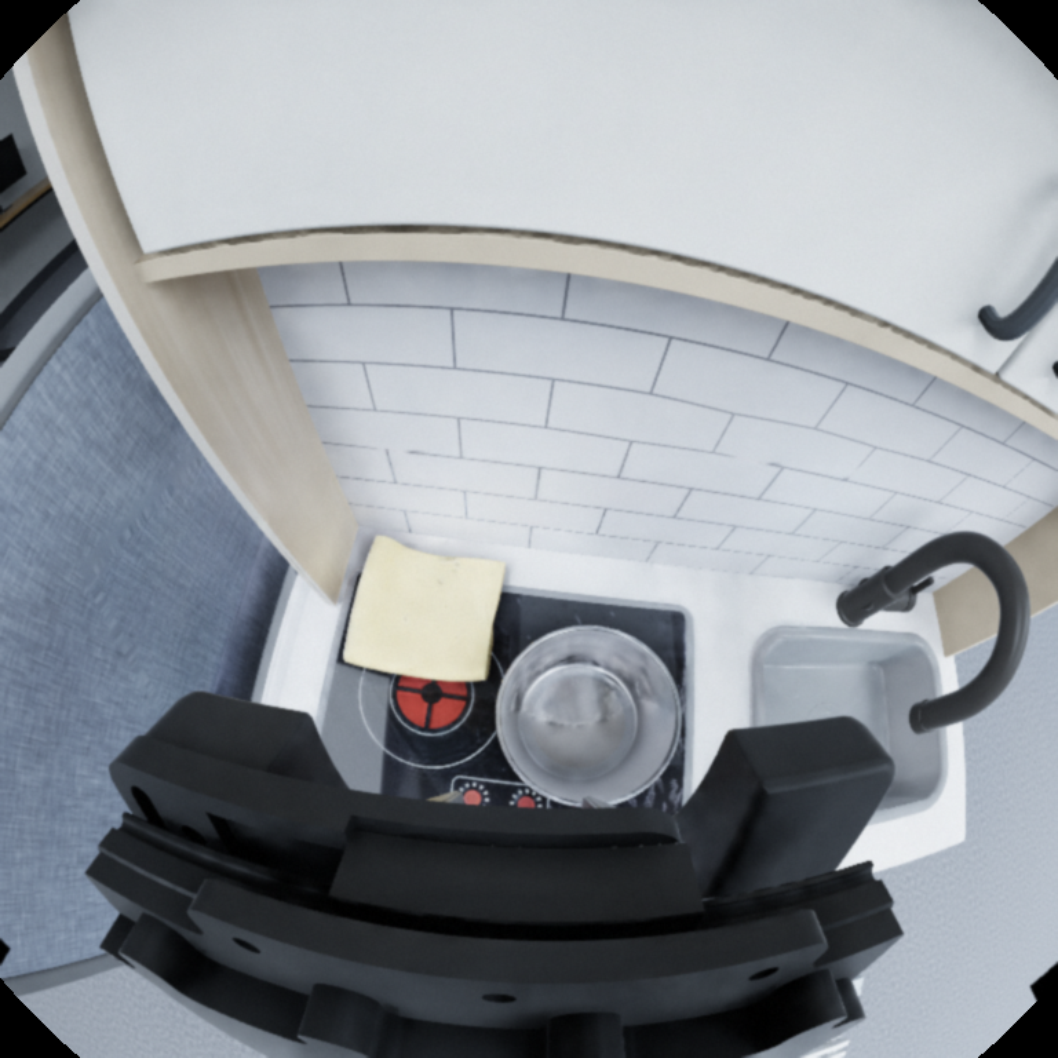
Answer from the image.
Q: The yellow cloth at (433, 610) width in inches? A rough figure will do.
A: 4 in
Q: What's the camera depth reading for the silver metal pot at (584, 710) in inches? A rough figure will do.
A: 13 in
